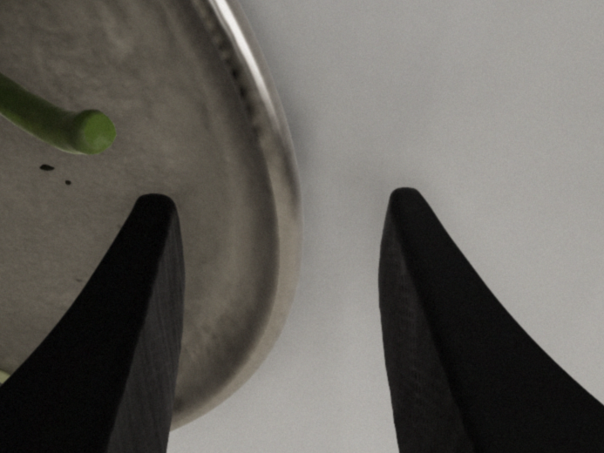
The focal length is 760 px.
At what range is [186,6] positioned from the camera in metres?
0.108

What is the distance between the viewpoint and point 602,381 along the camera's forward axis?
0.641ft

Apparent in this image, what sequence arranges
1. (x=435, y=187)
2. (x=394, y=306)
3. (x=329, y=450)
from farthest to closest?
1. (x=329, y=450)
2. (x=435, y=187)
3. (x=394, y=306)

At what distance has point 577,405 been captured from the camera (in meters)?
0.086

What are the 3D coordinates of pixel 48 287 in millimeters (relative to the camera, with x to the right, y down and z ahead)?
(-63, 15, 188)

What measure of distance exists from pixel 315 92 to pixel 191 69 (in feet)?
0.074

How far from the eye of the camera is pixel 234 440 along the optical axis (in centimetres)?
25.2

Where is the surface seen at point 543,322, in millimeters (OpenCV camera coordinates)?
(56, 22, 179)

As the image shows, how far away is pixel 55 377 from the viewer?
0.088 m

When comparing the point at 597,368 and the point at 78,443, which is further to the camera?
the point at 597,368

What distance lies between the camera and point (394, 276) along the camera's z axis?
11.7 centimetres

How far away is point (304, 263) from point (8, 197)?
67 mm

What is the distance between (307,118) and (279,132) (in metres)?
0.023

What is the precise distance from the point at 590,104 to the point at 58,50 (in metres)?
0.091

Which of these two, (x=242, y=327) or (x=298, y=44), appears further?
(x=242, y=327)

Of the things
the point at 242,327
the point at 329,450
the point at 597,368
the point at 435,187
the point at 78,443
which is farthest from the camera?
the point at 329,450

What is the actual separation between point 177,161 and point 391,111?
43mm

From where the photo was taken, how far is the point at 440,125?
135 millimetres

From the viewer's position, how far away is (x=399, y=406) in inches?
4.62

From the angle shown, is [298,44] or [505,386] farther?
[298,44]

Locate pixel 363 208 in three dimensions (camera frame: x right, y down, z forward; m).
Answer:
(0.013, -0.004, 0.155)

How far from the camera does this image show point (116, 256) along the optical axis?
10.9 centimetres
